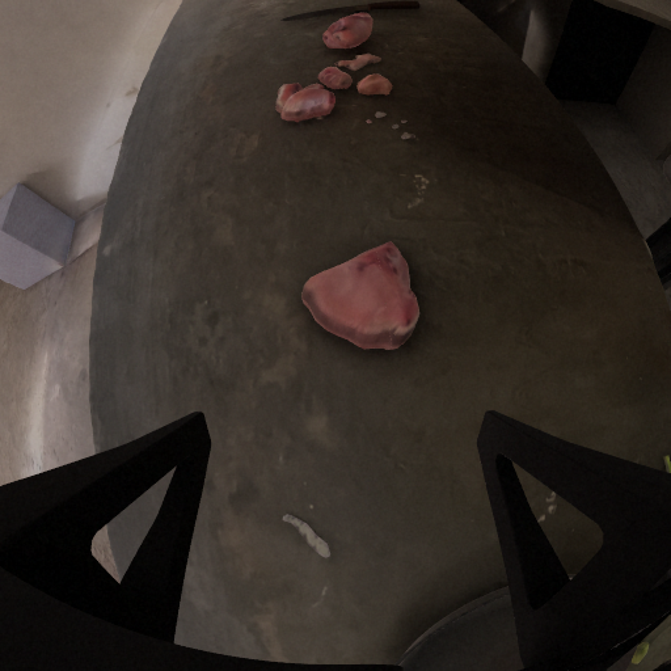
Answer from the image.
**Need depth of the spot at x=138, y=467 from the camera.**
0.061 m

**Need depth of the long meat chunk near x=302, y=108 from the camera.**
0.354 m

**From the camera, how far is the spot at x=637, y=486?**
0.039 m

